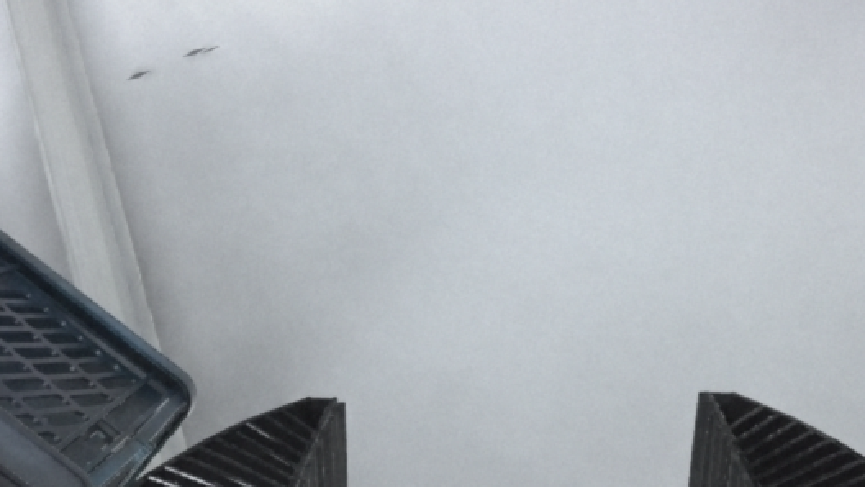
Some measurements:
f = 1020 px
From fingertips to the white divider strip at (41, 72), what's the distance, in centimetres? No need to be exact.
about 44 centimetres
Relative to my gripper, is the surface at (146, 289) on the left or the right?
left
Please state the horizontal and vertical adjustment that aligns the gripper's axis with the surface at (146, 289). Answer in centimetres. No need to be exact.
left by 20 centimetres, down by 10 centimetres
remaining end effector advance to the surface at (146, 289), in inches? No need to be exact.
about 13 inches
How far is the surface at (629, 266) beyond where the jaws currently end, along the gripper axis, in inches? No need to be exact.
about 11 inches
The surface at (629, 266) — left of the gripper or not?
nope
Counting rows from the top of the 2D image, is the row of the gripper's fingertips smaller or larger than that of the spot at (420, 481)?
smaller
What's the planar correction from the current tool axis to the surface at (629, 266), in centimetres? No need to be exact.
right by 6 centimetres, down by 7 centimetres
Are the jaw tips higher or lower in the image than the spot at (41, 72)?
lower
